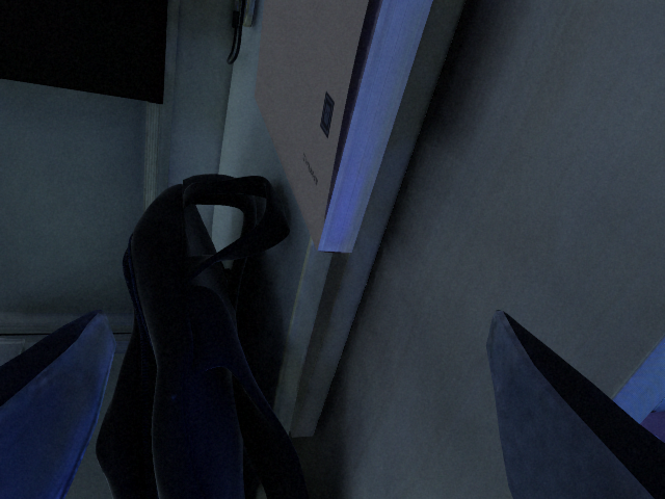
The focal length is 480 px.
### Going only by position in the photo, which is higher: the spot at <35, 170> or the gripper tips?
the spot at <35, 170>

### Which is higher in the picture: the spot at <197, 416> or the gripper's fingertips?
the gripper's fingertips

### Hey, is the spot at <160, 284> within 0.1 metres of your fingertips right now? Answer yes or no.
no

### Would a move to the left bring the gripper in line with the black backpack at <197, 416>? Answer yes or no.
yes

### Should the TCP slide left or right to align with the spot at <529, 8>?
right

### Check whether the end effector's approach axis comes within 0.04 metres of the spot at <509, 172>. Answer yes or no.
no

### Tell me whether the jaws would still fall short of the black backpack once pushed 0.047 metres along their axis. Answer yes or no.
yes

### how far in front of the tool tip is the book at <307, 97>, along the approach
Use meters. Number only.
0.164

